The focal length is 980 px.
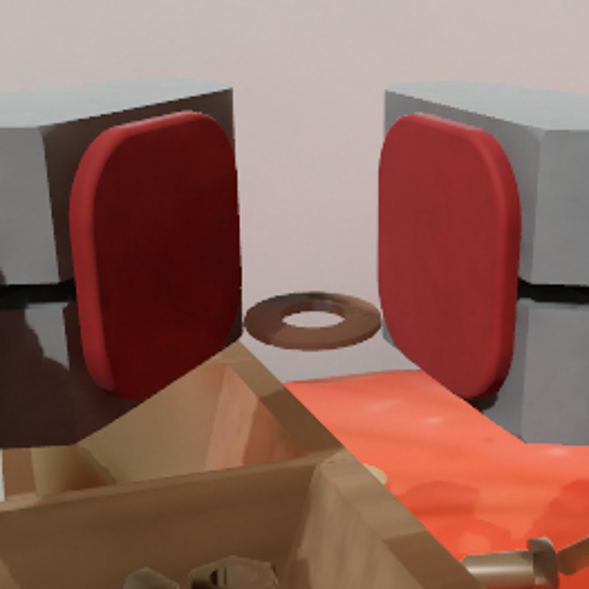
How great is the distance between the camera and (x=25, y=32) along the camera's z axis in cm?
31.7

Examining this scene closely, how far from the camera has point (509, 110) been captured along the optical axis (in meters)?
0.11

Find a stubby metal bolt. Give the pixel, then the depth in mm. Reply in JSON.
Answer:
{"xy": [500, 567], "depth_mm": 193}

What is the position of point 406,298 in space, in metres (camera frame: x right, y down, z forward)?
(0.014, 0.001, 0.122)

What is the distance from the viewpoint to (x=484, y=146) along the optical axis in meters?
0.10

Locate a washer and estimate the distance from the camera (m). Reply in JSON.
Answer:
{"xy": [357, 323], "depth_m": 0.139}

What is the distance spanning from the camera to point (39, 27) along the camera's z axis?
1.045 feet

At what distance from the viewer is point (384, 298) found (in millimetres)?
129

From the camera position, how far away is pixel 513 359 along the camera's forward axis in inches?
4.10

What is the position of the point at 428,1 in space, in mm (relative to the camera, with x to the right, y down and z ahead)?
(50, -107, 362)

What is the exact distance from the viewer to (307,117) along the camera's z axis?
354 millimetres

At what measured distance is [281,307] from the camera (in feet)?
0.48
